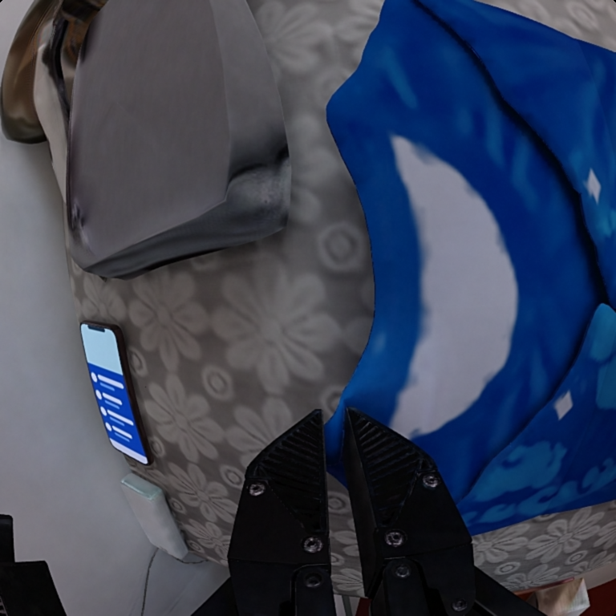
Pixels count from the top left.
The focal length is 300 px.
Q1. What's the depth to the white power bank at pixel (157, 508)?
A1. Approximately 0.273 metres.

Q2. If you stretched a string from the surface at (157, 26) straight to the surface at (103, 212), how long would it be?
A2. That's roughly 0.126 metres.

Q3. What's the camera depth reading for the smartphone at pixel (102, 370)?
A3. The smartphone at pixel (102, 370) sits about 0.259 metres away.

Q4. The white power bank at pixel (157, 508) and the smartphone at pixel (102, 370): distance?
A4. About 0.182 metres apart.

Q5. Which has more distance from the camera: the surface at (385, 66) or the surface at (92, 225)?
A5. The surface at (92, 225) is the more distant one.

